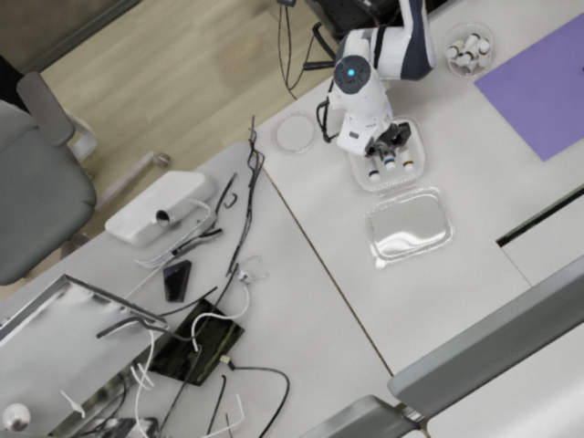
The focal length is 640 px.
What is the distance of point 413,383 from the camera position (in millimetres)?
920

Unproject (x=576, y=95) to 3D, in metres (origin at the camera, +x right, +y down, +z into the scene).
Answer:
(0.627, -0.273, 1.412)

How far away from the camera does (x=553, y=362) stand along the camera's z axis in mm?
1237

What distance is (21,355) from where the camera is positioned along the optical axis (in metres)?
1.154

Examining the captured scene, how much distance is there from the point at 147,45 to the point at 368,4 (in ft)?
5.170

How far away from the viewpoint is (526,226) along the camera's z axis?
1.454 m

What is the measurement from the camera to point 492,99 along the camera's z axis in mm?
1471

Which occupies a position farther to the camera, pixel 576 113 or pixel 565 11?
pixel 565 11

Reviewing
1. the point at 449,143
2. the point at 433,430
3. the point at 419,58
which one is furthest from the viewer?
the point at 449,143

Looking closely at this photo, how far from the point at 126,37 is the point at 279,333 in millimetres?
1997

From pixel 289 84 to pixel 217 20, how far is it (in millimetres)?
518

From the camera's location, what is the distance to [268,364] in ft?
4.635

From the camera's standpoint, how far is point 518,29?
1.517m

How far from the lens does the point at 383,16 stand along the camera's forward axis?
2.125 m

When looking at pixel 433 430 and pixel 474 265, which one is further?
pixel 474 265

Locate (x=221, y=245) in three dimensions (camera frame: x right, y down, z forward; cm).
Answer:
(-17.2, 6.3, 155.8)

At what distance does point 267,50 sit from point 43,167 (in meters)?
1.022
